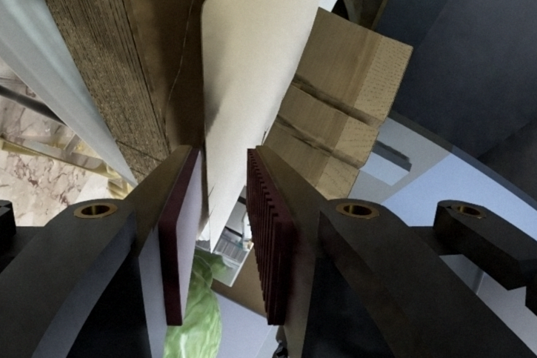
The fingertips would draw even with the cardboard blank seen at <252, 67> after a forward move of 2.4 centimetres.
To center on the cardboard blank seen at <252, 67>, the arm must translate right.
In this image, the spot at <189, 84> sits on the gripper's left.
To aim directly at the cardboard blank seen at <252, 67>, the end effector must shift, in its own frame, up.
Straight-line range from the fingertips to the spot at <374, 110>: 29.1 centimetres.
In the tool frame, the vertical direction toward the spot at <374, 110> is up.
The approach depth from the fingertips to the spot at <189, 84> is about 2.0 centimetres.
